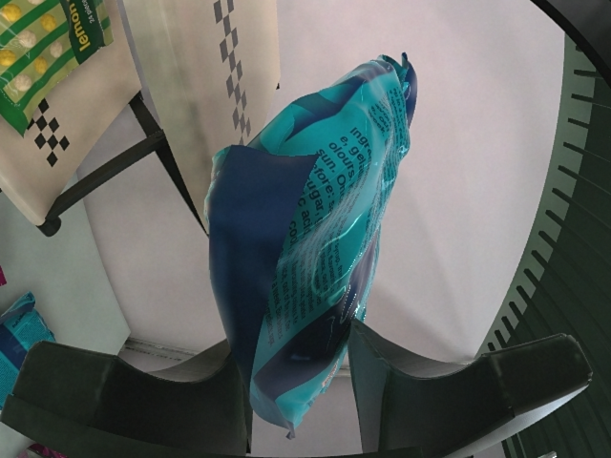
What depth would a depth sensor at the camera report for the blue candy bag @ <327, 171> in mm?
58
When you look at this picture and think about how far things are from the camera, which would you say is nearer, the surface at <468, 269> or the surface at <50, 163>?
surface at <50, 163>
What's the depth of the surface at <419, 220> in this frame in mm?
499
which one is more distant the surface at <406, 38> or the surface at <187, 98>
surface at <406, 38>
What's the range from the camera to the surface at <24, 252> in mm?
354
Can you tell how far the surface at <442, 40> is from the camera in mm?
360
